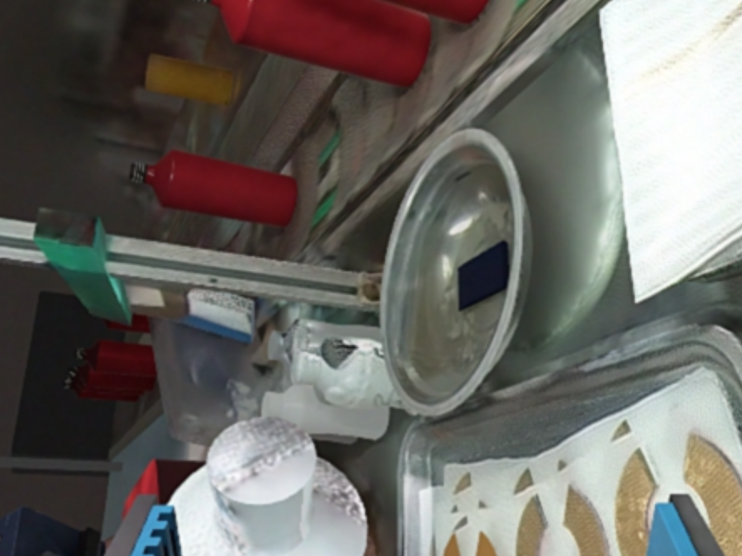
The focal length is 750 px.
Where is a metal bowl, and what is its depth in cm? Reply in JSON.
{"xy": [454, 226], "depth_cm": 60.4}
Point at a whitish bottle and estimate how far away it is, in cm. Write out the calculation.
Position in the image: (347, 370)
Endpoints: (351, 408), (359, 338)
Size in pixels = sqrt((359 - 351)^2 + (408 - 338)^2) = 70 px
Real size: about 5.6 cm
Depth = focal length * real size / size in pixels = 750 * 5.6 / 70 = 60.0 cm
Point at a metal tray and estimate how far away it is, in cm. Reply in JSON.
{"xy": [657, 357], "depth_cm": 36.9}
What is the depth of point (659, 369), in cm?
37.5
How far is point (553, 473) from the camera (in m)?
0.45
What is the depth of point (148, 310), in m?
0.78
